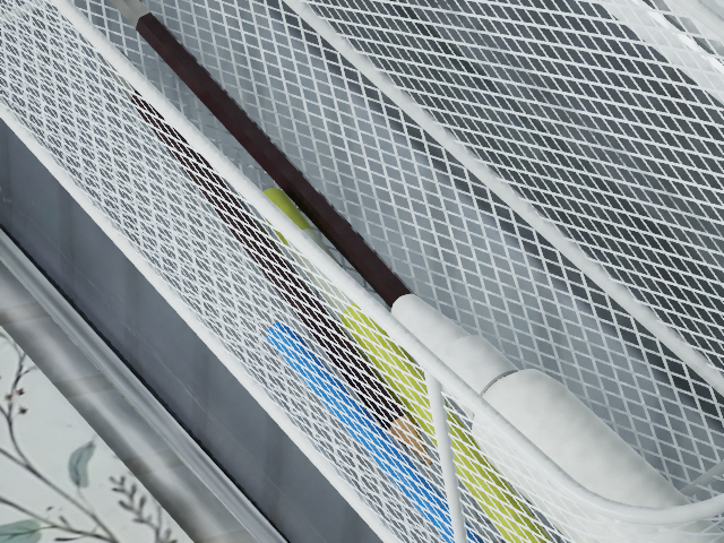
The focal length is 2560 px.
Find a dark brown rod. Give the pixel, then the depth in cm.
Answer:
[337, 231], 67.0 cm

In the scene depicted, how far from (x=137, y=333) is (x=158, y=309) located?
34mm

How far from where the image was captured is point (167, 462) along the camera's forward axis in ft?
3.613

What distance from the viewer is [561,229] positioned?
29.85 inches

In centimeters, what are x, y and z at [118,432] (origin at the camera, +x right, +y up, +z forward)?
(-10.6, -7.0, 111.0)

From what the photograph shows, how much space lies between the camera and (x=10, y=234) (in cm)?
121.1

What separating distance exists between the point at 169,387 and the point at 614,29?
488 millimetres

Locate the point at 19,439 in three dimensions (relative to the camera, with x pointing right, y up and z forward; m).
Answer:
(-0.147, -0.072, 1.101)

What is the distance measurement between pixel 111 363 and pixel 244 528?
0.115 metres

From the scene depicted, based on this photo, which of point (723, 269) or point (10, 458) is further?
point (10, 458)

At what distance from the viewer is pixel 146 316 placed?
3.657 ft

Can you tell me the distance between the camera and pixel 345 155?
87.3cm

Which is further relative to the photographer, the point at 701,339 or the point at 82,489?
the point at 82,489

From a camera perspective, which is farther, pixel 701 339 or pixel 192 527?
pixel 192 527

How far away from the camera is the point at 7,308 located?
1168mm

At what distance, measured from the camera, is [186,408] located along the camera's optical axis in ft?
3.657

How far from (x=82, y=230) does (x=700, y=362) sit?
54.4 centimetres

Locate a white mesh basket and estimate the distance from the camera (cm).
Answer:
[178, 121], 56.7 cm

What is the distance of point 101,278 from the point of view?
1.142m
